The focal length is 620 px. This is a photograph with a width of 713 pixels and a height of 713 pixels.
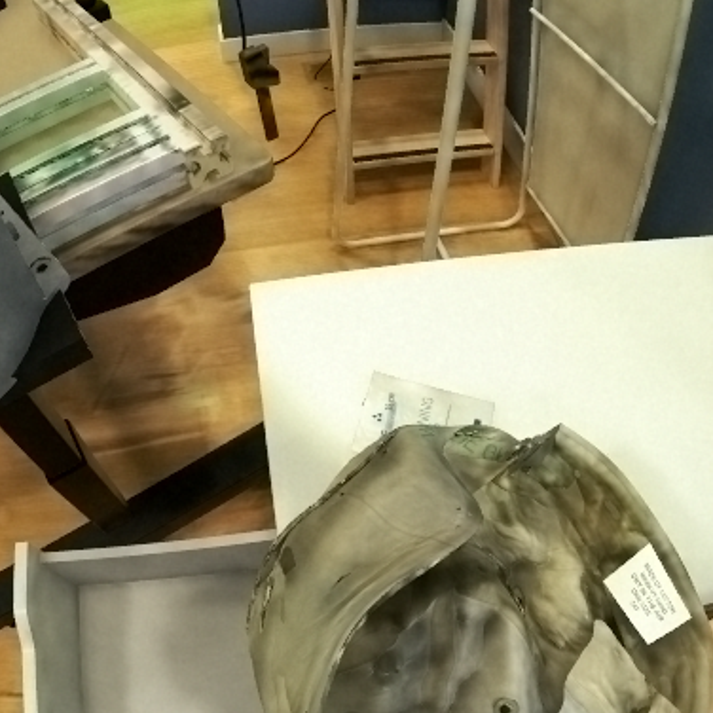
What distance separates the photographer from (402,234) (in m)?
1.475

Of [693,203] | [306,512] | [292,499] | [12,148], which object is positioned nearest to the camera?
[306,512]

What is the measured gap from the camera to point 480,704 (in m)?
0.185

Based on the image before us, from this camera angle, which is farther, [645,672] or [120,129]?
[120,129]

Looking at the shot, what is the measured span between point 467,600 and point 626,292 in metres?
0.328

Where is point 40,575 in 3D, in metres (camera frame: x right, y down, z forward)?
(-0.341, 0.242, 0.588)

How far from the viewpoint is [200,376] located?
126.2 cm

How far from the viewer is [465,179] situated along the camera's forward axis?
1.627 meters

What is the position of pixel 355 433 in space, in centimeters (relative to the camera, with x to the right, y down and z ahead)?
(0.0, 4.6, 37.4)

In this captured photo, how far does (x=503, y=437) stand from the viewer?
25.2 cm

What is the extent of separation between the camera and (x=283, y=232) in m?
1.495

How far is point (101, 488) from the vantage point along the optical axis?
2.597ft

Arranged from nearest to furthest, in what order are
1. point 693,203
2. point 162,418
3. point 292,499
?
point 292,499, point 693,203, point 162,418

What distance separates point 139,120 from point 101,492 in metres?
0.533

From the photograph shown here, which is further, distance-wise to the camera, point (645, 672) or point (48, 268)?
point (48, 268)

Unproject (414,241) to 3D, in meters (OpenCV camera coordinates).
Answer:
(0.142, -0.277, 1.490)

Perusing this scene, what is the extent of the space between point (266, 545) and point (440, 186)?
1.562 ft

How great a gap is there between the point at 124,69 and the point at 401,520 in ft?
1.883

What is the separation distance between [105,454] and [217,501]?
31.7cm

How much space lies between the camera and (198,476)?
98.6cm

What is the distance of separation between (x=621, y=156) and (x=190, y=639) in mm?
984

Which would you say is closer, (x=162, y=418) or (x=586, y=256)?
(x=586, y=256)

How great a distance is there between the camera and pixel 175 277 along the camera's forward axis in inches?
22.98
